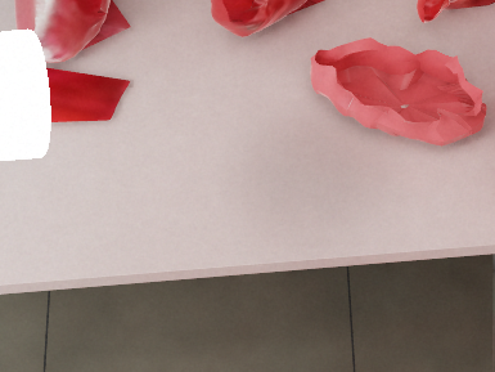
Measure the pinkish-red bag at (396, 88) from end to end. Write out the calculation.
Physical size: about 28.7 cm
Edges: (311, 70), (487, 108)
Size in pixels = sqrt((487 - 311)^2 + (108 - 70)^2) = 180 px
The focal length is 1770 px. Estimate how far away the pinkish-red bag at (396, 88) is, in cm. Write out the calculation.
Distance from the camera = focal length * physical size / size in pixels = 1770 * 28.7 / 180 = 282.2 cm
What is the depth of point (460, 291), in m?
3.525
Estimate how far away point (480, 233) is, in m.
2.679
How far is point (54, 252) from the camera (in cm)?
268.3
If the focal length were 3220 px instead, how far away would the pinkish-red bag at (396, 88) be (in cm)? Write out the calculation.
Distance from the camera = focal length * physical size / size in pixels = 3220 * 28.7 / 180 = 513.4 cm
